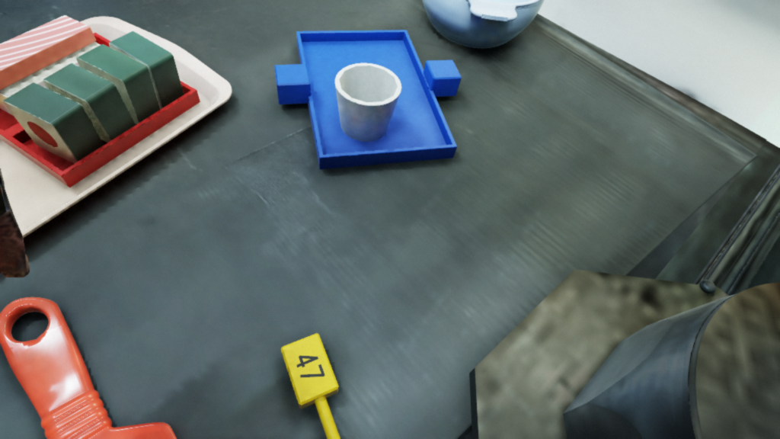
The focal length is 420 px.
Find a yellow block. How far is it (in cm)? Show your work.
Position in the image: (318, 381)
Edge pixels: (295, 396), (337, 383)
Span in the image = √((337 − 295)² + (396 − 383)²) = 44 px
True span ≈ 2.0 cm
Depth = focal length × true span ÷ span in the image = 420 × 2.0 ÷ 44 = 19.1 cm
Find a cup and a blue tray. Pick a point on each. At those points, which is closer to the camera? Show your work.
Cup: at (373, 106), depth ≈ 27.8 cm
Blue tray: at (389, 49), depth ≈ 38.2 cm
Compare the depths: 27.8 < 38.2
Closer: cup
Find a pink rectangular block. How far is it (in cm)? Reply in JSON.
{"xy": [14, 66], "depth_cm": 26.2}
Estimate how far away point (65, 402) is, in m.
0.19
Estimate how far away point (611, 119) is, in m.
0.37
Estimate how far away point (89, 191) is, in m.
0.25
